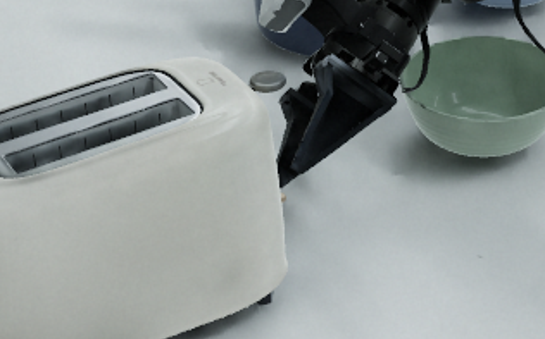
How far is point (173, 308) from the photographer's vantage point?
1004 millimetres

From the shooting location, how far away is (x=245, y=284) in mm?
1026

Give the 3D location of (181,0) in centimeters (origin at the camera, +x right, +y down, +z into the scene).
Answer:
(-9.0, -16.7, 146.4)

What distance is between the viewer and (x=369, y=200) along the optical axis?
46.06 inches

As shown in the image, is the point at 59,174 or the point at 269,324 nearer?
the point at 59,174

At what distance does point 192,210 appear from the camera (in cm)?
97.5

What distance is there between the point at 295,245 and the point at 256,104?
170 mm

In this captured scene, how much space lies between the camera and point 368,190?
118.2cm

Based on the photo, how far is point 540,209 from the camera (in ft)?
3.776

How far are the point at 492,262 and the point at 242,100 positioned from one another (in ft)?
0.791

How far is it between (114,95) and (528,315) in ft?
1.078

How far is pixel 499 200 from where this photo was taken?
1.162 meters

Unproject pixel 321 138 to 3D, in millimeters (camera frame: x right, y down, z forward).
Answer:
(36, -23, 1084)

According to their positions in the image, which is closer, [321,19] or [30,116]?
[30,116]

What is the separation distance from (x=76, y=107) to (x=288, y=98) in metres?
0.201

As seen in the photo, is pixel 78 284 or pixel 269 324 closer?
pixel 78 284

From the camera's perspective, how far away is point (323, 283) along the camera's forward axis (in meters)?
1.086
